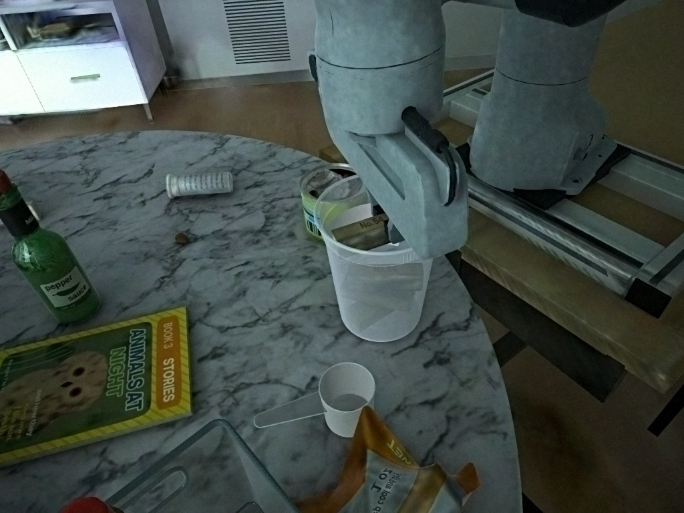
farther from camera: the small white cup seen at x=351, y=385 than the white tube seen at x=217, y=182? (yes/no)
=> No
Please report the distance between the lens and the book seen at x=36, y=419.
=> Roughly 41.8 centimetres.
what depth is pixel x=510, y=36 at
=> 53.3 centimetres from the camera.
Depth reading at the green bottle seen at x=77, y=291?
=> The camera is 48.9 centimetres from the green bottle seen at x=77, y=291.
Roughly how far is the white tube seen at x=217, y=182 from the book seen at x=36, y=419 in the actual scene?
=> The distance is about 36.0 centimetres.
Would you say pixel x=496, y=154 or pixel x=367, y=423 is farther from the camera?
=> Pixel x=496, y=154 is more distant.
